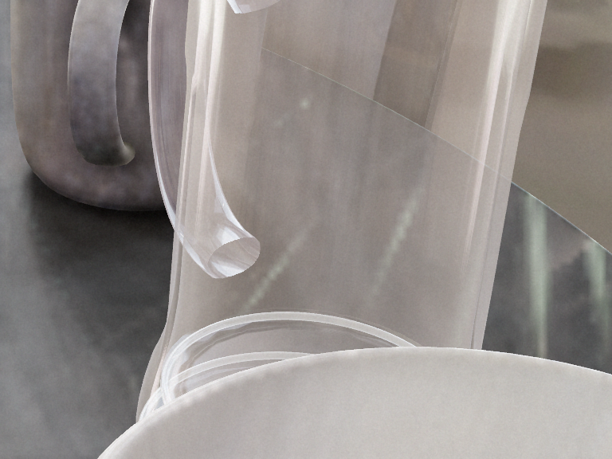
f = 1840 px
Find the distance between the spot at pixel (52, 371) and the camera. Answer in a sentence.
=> The spot at pixel (52, 371) lies at roughly 52.8 cm from the camera.
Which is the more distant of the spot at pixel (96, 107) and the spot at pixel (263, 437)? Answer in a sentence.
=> Depth comparison of the spot at pixel (96, 107) and the spot at pixel (263, 437): the farther is the spot at pixel (96, 107).
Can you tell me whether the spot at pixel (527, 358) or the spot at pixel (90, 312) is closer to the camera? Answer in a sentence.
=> In the depth comparison of the spot at pixel (527, 358) and the spot at pixel (90, 312), the closer one is the spot at pixel (527, 358).
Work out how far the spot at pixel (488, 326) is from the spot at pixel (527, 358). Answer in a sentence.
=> The straight-line distance between the spot at pixel (488, 326) and the spot at pixel (527, 358) is 17.5 cm.
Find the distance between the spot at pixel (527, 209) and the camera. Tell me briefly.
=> The spot at pixel (527, 209) sits 66.0 cm from the camera.
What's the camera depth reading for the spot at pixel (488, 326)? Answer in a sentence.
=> Looking through the camera, the spot at pixel (488, 326) is about 58.1 cm away.
